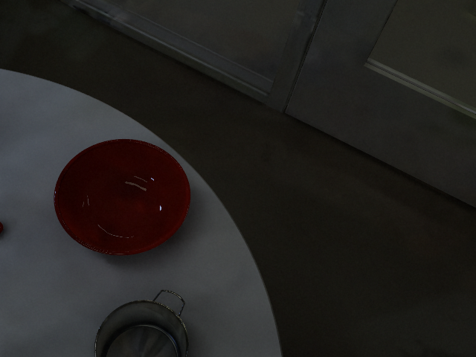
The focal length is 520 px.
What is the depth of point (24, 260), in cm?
62.7
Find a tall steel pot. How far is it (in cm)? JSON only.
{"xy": [137, 325], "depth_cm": 60.7}
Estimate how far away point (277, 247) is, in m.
1.53
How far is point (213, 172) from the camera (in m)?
1.63
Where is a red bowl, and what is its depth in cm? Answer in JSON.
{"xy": [140, 203], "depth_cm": 68.9}
